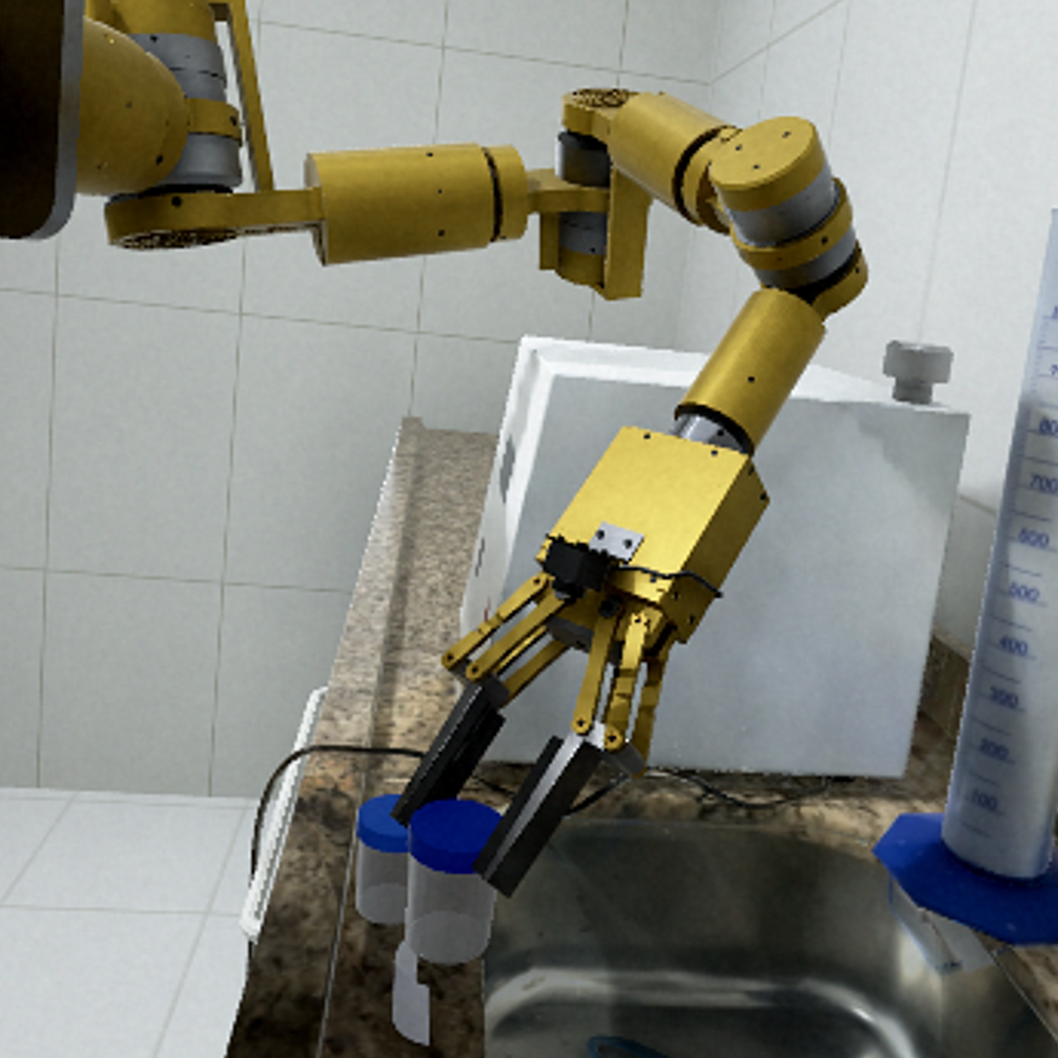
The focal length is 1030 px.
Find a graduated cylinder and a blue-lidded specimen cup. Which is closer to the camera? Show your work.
Graduated cylinder: at (1038, 568), depth ≈ 63.6 cm
Blue-lidded specimen cup: at (461, 912), depth ≈ 45.5 cm
Comparison: 45.5 < 63.6
Answer: blue-lidded specimen cup
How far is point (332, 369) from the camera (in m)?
2.179
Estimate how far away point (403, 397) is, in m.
2.205
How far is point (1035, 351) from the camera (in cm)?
63.9
